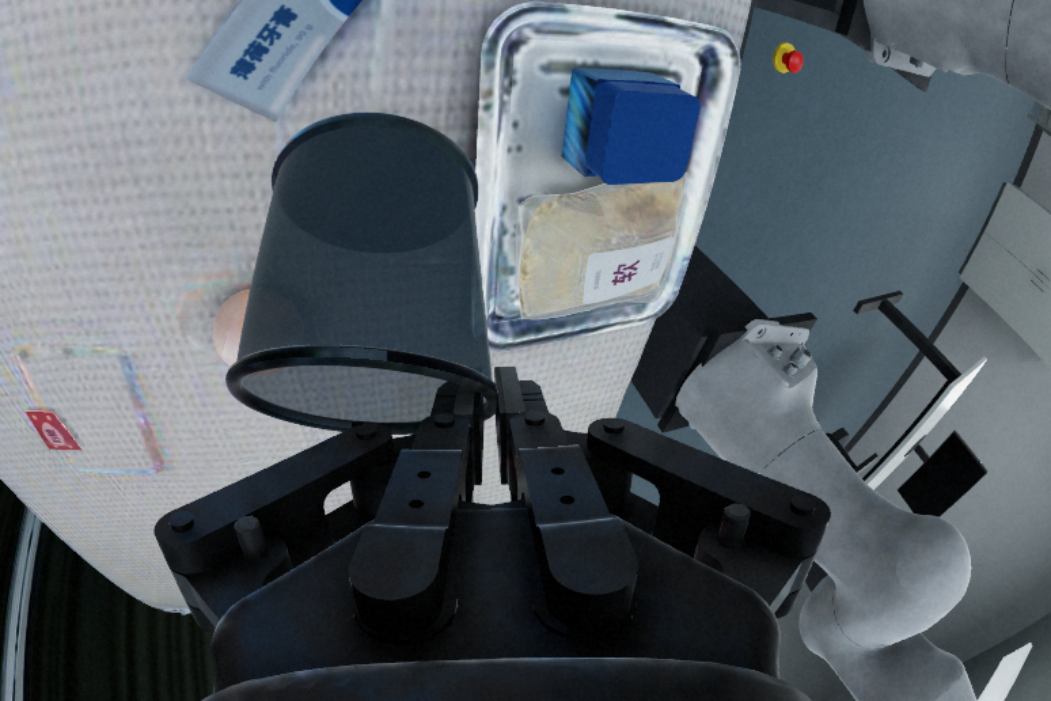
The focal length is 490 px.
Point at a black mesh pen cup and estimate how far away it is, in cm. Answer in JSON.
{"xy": [337, 334], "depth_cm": 11.6}
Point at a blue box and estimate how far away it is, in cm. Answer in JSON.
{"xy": [645, 129], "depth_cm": 25.2}
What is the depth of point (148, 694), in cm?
51.6
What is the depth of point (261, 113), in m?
0.234
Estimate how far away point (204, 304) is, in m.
0.297
